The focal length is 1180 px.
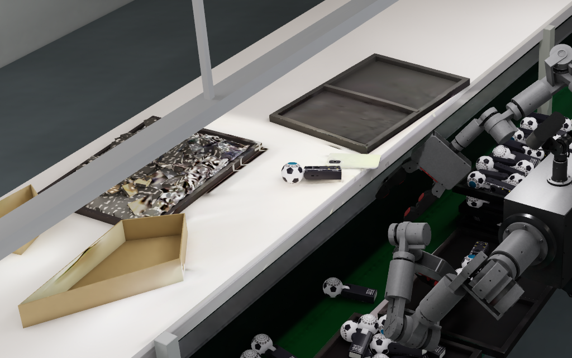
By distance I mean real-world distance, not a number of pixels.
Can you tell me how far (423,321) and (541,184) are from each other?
1.668 feet

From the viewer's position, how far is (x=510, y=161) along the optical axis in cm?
408.6

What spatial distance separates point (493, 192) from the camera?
3.983 m

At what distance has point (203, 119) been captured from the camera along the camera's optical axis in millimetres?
2474

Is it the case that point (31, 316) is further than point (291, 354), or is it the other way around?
point (291, 354)

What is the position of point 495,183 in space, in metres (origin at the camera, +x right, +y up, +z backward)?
(0.705, -0.016, -3.968)

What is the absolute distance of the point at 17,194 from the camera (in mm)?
3414

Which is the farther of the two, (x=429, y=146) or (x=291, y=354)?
(x=429, y=146)

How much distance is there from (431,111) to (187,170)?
0.841 metres

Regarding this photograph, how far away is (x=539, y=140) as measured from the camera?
3.162 meters

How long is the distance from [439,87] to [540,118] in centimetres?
59.9

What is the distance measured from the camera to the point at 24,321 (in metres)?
2.937

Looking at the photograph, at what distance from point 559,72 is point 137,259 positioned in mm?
1455

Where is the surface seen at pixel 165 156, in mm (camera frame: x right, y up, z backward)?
(-360, 66, -3509)

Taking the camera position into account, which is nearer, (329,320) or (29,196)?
(29,196)

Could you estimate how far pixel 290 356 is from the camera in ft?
11.604

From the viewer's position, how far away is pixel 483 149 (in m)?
4.601
